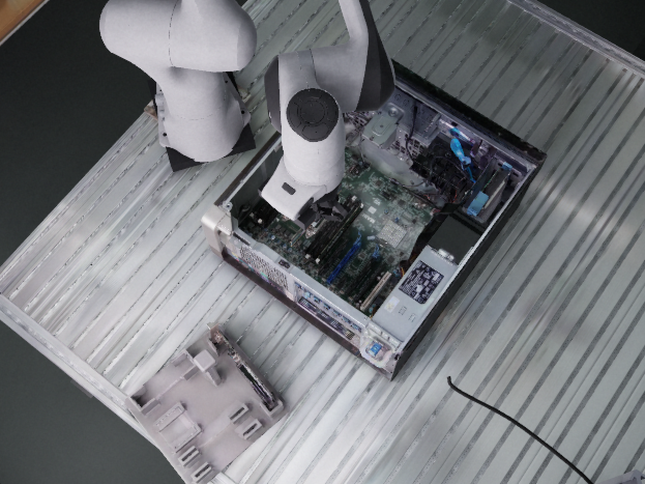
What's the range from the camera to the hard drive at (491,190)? about 5.0 feet
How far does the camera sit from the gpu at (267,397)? about 4.9 feet
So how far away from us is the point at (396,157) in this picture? about 5.6 feet
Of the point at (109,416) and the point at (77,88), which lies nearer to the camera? the point at (109,416)
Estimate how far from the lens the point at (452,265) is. about 4.8 feet
